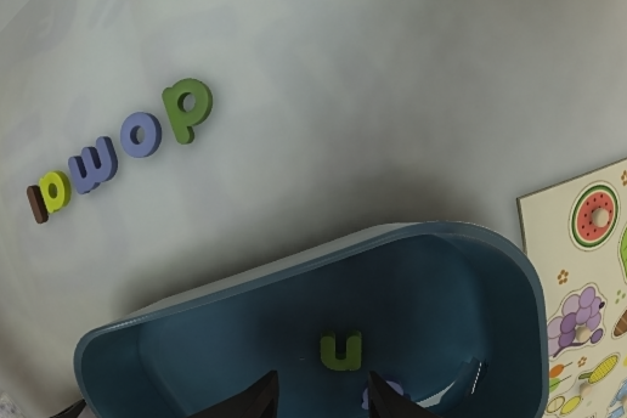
How much up-down offset separates the wooden puzzle board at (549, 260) from the TCP's approach line in the tool frame?
In the wrist view, the vertical jog that puts the tool tip in line with the wooden puzzle board is 4.7 cm up.
What move do the gripper fingers need, in their own frame, to reach the point at (117, 63)?
In the tool frame, the point at (117, 63) is offset from the fingertips by 12.2 cm to the left, 16.4 cm up and 4.0 cm forward.
Give the fingertip-relative position of the point at (204, 22), gripper frame.
Expressed in the hand's own frame, the displacement to the point at (204, 22) is 6.4 cm to the left, 17.9 cm up and 3.9 cm forward.
the point at (479, 416) less than 8.1 cm from the end effector fingertips
Return a boolean.
false
What direction, left or right, puts the gripper in line with the wooden puzzle board?
Horizontally, the wooden puzzle board is offset from the gripper to the right.
